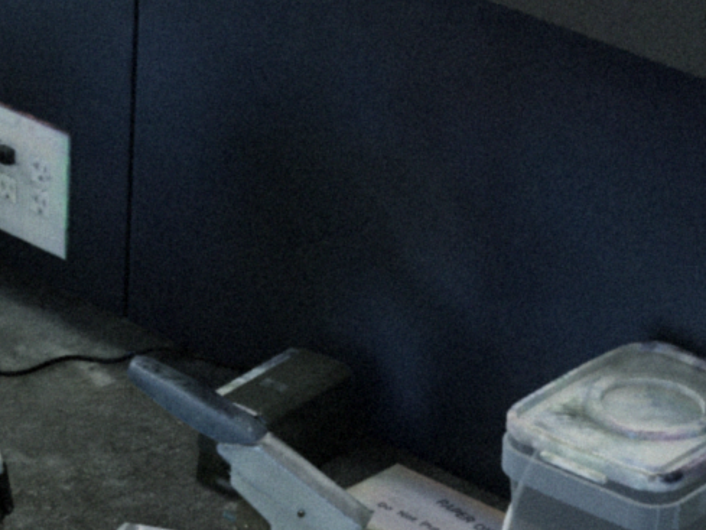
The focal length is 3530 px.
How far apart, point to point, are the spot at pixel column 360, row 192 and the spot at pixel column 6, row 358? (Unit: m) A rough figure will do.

Best guess: 0.5 metres.

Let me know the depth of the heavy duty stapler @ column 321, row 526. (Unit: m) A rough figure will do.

Roughly 3.2 metres.

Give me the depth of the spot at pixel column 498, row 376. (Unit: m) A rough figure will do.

Looks like 3.4 metres.

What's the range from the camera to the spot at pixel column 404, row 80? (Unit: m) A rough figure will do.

Somewhere near 3.4 metres.

